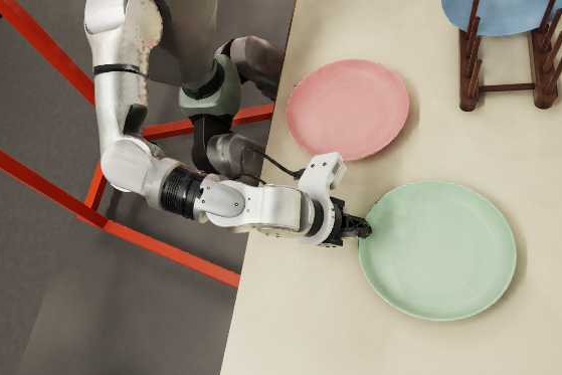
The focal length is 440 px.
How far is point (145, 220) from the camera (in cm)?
169.9
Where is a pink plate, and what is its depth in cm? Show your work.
Location: (344, 107)
Opposite edges: (285, 110), (409, 110)
Size in pixels = 409 - 285 = 124 px
Real size ≈ 19.5 cm
Depth = focal length × real size / size in pixels = 440 × 19.5 / 124 = 69.2 cm
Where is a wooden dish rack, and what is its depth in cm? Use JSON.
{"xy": [541, 77], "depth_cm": 63.7}
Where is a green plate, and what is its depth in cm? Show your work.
Location: (455, 244)
Opposite edges: (437, 180), (437, 320)
Size in pixels = 320 - 180 = 140 px
Real size ≈ 19.1 cm
Depth = focal length × real size / size in pixels = 440 × 19.1 / 140 = 60.0 cm
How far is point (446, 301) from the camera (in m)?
0.567
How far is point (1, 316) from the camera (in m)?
1.718
